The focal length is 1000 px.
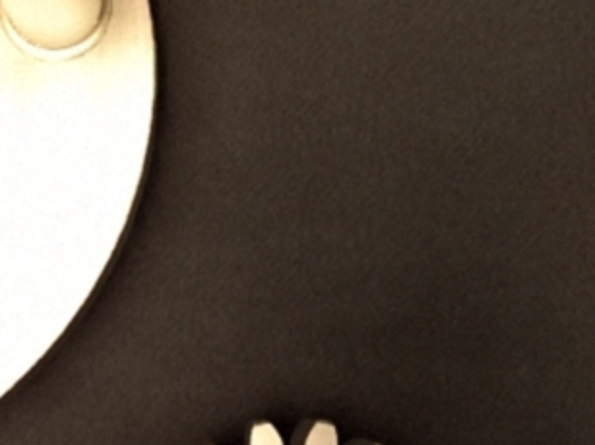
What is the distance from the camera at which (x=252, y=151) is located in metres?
0.167

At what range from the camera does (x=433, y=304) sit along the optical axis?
0.541 feet

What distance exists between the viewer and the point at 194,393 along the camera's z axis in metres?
0.159

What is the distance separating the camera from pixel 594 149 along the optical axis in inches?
6.78

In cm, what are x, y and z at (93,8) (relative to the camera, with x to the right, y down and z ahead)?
(-3.2, -3.3, 15.5)

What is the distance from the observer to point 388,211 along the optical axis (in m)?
0.167

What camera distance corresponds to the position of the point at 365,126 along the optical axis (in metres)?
0.170

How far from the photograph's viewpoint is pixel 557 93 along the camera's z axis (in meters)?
0.174

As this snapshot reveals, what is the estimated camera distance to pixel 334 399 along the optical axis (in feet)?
0.527

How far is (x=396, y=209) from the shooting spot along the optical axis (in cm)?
16.7
